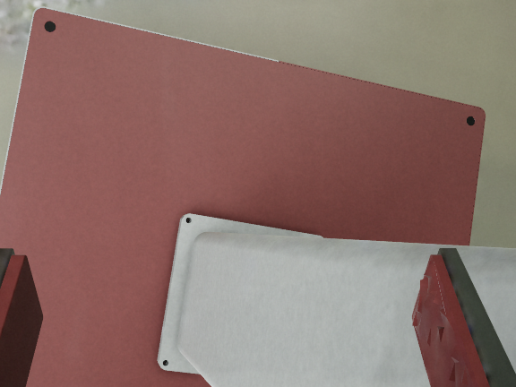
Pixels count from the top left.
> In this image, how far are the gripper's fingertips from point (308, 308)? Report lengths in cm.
24.1cm.
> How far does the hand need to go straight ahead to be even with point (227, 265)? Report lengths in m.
0.293m.
